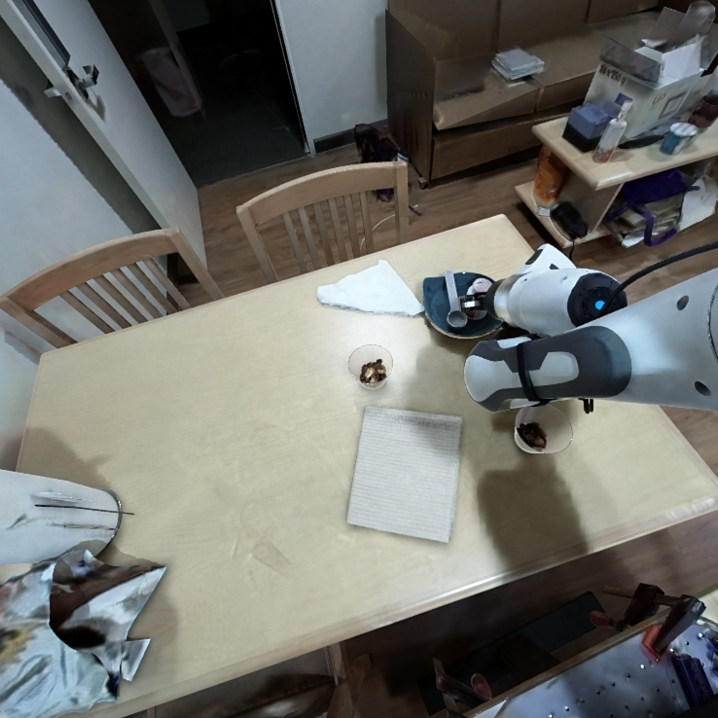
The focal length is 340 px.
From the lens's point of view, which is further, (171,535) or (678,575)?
(678,575)

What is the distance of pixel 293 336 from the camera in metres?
0.792

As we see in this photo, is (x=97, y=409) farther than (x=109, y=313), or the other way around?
(x=109, y=313)

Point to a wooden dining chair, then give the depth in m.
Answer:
(298, 193), 0.912 m

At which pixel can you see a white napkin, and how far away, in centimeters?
[382,286], 82.8 centimeters

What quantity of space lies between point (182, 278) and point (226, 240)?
37.1cm

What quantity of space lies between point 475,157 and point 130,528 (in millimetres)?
2410

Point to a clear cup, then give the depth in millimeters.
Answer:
(366, 351), 691 millimeters

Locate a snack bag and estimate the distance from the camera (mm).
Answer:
[43, 611], 461 mm

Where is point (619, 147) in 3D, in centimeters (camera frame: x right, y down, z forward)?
(113.2, -92.5, 148.6)

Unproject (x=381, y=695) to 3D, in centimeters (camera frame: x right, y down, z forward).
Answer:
(6.8, 104.5, 104.3)

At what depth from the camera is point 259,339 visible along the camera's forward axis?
2.621ft

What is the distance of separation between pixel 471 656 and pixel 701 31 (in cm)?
243.8

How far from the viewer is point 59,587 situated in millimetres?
567

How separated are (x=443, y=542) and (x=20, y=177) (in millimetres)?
1617

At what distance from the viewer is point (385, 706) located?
102.9 cm

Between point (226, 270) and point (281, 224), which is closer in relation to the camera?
point (226, 270)

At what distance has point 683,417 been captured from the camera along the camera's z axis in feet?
4.399

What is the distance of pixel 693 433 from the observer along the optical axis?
1.310 metres

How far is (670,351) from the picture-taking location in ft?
0.790

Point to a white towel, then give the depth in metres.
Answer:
[399, 468], 0.613 metres

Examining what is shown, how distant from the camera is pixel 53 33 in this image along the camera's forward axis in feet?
3.646
